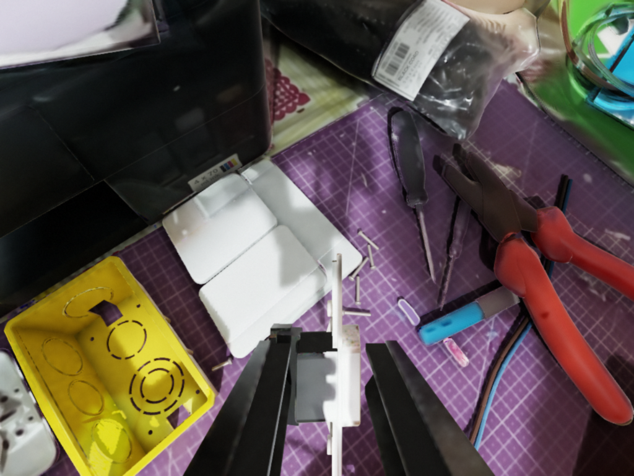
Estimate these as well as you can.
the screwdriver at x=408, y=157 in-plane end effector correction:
6.9 cm right; 9.8 cm up
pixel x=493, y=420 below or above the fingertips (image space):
below
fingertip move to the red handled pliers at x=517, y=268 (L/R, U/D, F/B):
13.3 cm right; 1.8 cm up; 10.4 cm forward
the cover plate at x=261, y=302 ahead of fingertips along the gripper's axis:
9.9 cm
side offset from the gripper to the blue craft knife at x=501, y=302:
12.8 cm right
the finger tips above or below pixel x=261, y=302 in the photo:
below
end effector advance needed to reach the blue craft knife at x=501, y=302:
11.3 cm
